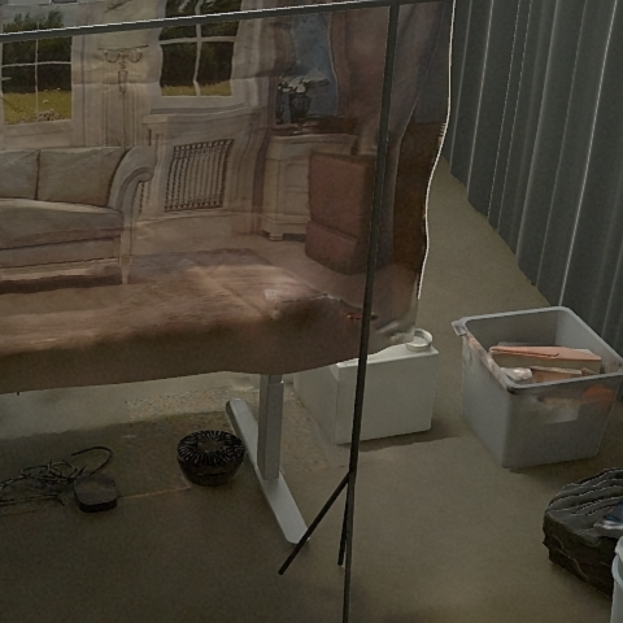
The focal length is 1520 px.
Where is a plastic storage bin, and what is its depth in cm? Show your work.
Position in the image: (497, 415)
Edges: (532, 309), (550, 463)
Size in pixels = √((550 - 532)² + (463 - 309)²) = 155 px
Actual size ≈ 47.5 cm
Distance = focal length × actual size / size in pixels = 1520 × 47.5 / 155 = 465.8 cm
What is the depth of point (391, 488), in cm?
452.6
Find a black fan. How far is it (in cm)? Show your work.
Position in the image: (197, 449)
Edges: (176, 458), (245, 458)
Size in pixels = 245 - 176 = 69 px
Actual size ≈ 20.3 cm
Distance = focal length × actual size / size in pixels = 1520 × 20.3 / 69 = 447.2 cm
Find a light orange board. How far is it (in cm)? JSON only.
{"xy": [575, 354], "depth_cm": 456.6}
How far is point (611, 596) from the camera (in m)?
4.15
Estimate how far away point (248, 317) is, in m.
3.73
